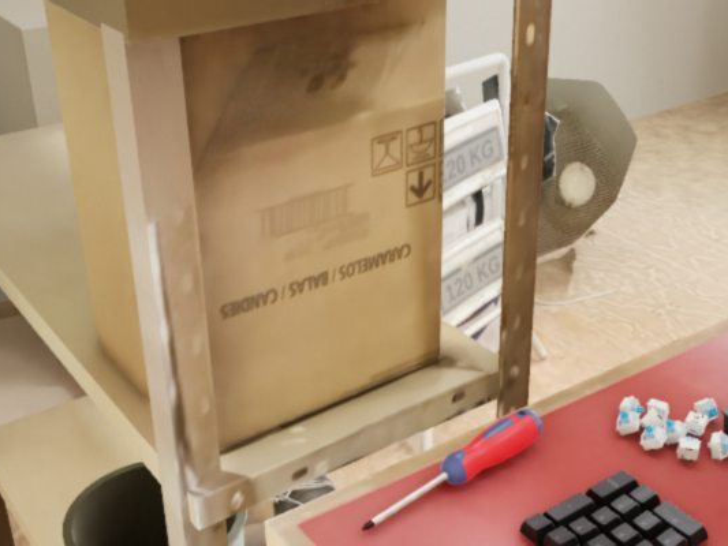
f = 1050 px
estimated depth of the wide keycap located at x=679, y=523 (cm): 68.2
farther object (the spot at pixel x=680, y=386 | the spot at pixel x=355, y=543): spot at pixel x=680, y=386
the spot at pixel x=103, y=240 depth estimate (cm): 90.9
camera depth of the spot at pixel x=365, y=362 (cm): 93.1
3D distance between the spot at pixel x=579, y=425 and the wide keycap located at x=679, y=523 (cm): 13.0
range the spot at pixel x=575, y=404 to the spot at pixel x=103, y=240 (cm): 42.2
